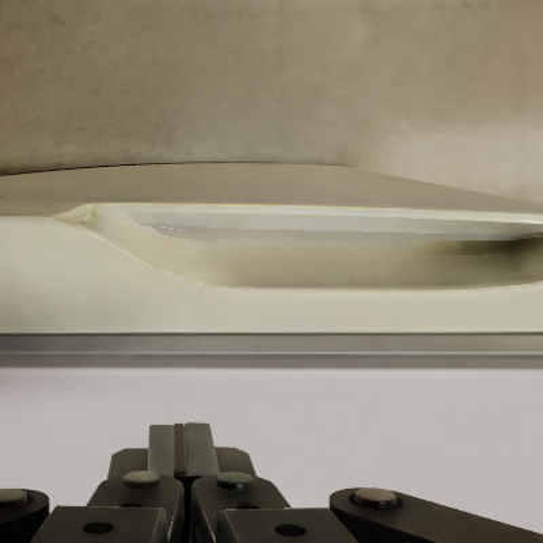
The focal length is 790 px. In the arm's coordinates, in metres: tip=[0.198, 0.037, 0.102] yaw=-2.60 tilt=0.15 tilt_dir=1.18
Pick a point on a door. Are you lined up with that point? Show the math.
Door: pixel (262, 281)
Going straight down, the gripper lands at: (213, 341)
Error right in the image: about 0.016 m
Error up in the image: about 0.021 m
Image right, in the arm's axes = (cos(yaw), sin(yaw)) = (cos(-2.60), sin(-2.60)) = (-0.857, -0.516)
Image up, in the arm's axes = (-sin(yaw), cos(yaw)) = (0.516, -0.857)
Move = error right * image right + error up * image up = 0.016 * (-0.857, -0.516) + 0.021 * (0.516, -0.857) = (-0.003, -0.026) m
New position = tip + move = (0.198, 0.037) + (-0.003, -0.026) = (0.195, 0.011) m
Length of the move = sqrt((-0.003)^2 + (-0.026)^2) = 0.026 m
Lined up (within 0.02 m)? 0.026 >= 0.02, so no
